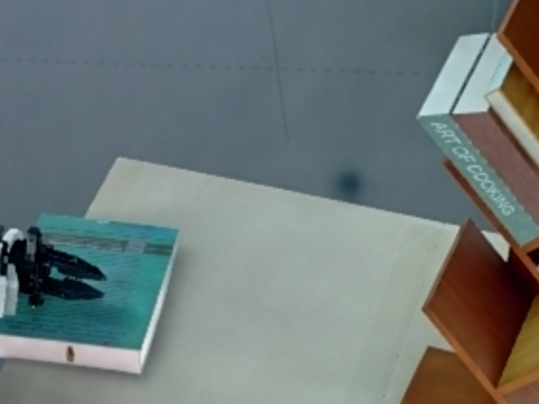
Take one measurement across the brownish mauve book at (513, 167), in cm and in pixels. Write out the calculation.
Physical span ≈ 16.5 cm
Edge pixels: (473, 71), (538, 226)
Span in the image = √((538 - 473)² + (226 - 71)²) = 168 px
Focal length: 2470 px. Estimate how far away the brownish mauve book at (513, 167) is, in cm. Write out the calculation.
Distance = focal length · physical span / span in the image = 2470 · 16.5 / 168 = 242.6 cm
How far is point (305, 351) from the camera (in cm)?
275.9
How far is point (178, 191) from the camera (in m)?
3.011
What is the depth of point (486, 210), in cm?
241.6
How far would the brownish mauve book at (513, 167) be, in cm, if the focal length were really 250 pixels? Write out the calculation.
Distance = focal length · physical span / span in the image = 250 · 16.5 / 168 = 24.6 cm
